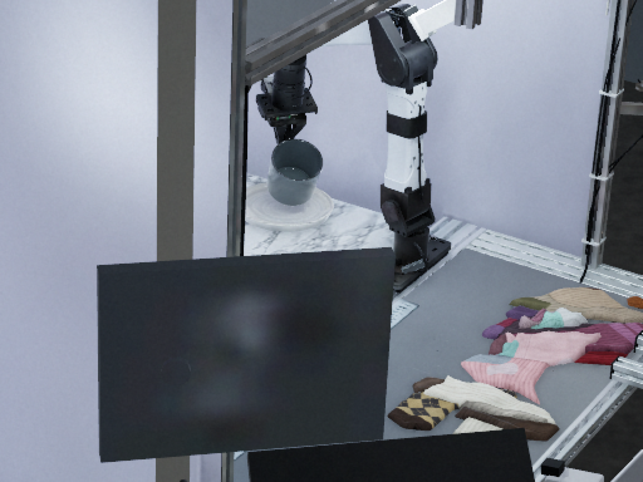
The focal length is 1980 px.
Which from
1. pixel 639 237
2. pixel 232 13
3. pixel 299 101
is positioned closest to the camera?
pixel 232 13

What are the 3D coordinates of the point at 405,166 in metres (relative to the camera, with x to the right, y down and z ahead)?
(0.145, -0.130, 3.449)

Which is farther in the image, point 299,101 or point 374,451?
point 299,101

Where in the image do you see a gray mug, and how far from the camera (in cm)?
(300, 158), 370.1 cm

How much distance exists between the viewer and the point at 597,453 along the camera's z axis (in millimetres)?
4418

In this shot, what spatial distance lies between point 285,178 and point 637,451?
127.0cm

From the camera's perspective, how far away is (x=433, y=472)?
7.535 ft

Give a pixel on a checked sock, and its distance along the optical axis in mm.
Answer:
(417, 407), 3132 mm

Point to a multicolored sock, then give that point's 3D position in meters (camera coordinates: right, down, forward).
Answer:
(535,323), at (0.364, 0.140, 3.369)

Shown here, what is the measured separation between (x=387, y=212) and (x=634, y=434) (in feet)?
4.17

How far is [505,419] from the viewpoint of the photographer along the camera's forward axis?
310.7cm

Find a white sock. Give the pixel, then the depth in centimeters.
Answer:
(504, 403), 315.0 centimeters

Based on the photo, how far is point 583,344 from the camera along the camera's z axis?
10.857ft

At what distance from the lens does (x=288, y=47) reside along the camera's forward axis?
2361 millimetres

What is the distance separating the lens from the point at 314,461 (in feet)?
7.50

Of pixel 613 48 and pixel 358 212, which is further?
pixel 358 212

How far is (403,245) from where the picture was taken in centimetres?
350.5

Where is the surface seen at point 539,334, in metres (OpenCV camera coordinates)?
(0.366, 0.157, 3.337)

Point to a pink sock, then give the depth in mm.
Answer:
(560, 347), 3307 mm

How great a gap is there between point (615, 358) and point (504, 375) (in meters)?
0.19

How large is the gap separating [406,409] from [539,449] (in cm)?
22.1

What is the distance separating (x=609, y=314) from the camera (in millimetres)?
3415
